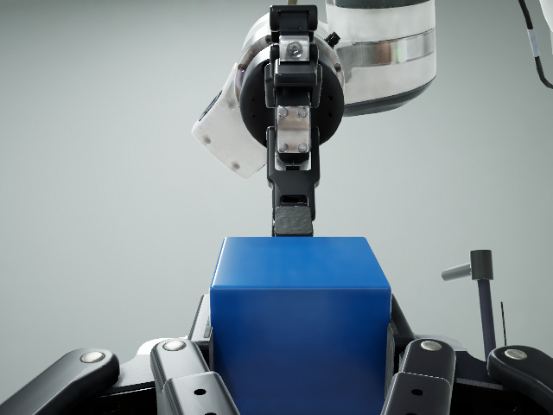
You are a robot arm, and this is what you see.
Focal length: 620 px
The 3D distance between the surface at 289,32 and the surface at 269,366 comes to 22.6 cm.
Of the surface at 303,145 and the surface at 482,266, the camera is farther from the surface at 482,266.
The real-world distance between the surface at 303,145 and the surface at 329,67 is approximately 7.1 cm.
The estimated distance from the surface at 149,346 to the surface at 482,266 is 129.3 cm.
